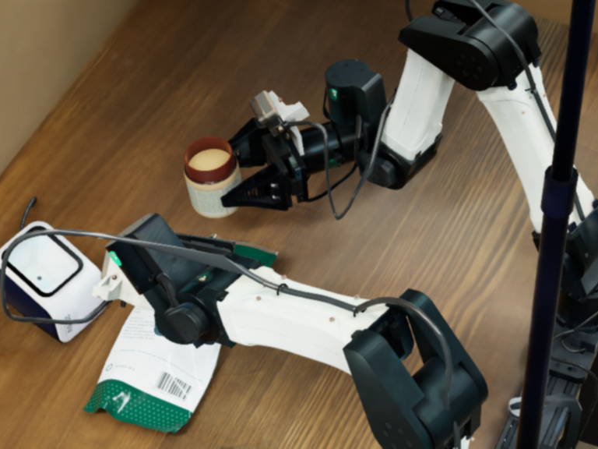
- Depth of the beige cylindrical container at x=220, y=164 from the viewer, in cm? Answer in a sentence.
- The beige cylindrical container at x=220, y=164 appears at a camera distance of 216 centimeters.
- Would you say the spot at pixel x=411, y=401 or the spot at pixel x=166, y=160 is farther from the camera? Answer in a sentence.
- Measured from the camera, the farther of the spot at pixel x=411, y=401 and the spot at pixel x=166, y=160 is the spot at pixel x=166, y=160.
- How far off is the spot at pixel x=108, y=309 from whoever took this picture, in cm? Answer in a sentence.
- The z-distance from the camera to the spot at pixel x=108, y=309 is 217 centimeters.
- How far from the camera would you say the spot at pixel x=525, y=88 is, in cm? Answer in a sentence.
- The picture puts the spot at pixel x=525, y=88 at a depth of 196 centimeters.
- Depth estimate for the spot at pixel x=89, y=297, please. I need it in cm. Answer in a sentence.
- The picture puts the spot at pixel x=89, y=297 at a depth of 213 centimeters.
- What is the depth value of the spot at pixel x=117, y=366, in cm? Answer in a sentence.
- The spot at pixel x=117, y=366 is at a depth of 208 centimeters.
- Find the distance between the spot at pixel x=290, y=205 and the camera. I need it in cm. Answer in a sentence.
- The estimated depth of the spot at pixel x=290, y=205 from the camera is 218 centimeters.
